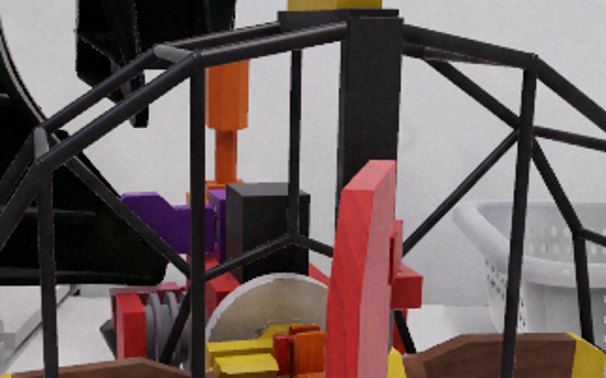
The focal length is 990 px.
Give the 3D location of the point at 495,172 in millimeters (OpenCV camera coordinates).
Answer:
(202, -17, 1045)

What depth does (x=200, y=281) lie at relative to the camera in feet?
0.78

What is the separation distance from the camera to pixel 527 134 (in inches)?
10.05

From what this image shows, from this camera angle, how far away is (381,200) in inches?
7.65

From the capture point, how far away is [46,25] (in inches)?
40.35

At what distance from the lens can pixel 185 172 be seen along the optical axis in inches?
41.26

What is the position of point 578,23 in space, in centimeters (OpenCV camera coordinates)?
(27.7, -16.5, 102.0)

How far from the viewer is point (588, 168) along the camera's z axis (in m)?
1.04

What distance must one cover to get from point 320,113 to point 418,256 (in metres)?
0.19

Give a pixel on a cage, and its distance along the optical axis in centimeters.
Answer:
(349, 8), 24.0 centimeters

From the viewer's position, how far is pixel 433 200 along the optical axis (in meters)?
1.05

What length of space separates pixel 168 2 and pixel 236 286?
0.826ft

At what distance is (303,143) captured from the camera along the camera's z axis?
104.2 centimetres

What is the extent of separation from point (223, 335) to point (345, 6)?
5.04 inches
